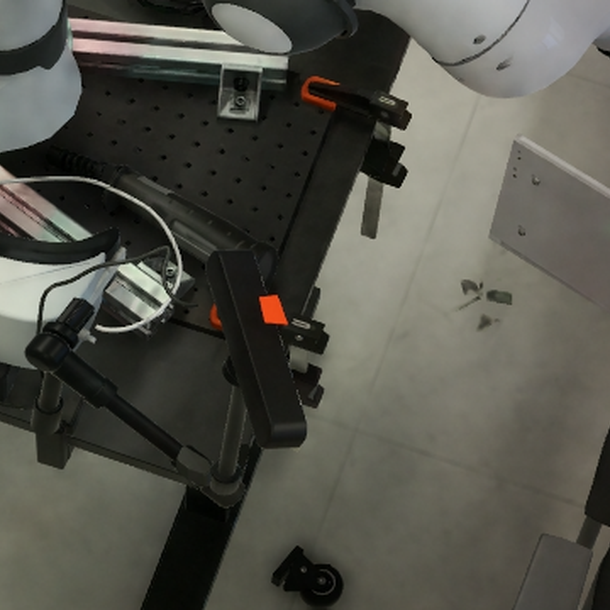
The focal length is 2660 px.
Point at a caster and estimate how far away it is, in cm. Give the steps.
Location: (299, 575)
Opposite edges: (281, 562), (340, 597)
Apparent size = √((340 - 281)² + (597 - 562)²) = 69 px
Actual size ≈ 8.0 cm
Depth = focal length · actual size / apparent size = 2660 · 8.0 / 69 = 308.4 cm
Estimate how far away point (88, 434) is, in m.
2.434
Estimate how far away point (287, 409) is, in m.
2.029
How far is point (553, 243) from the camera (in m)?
2.629
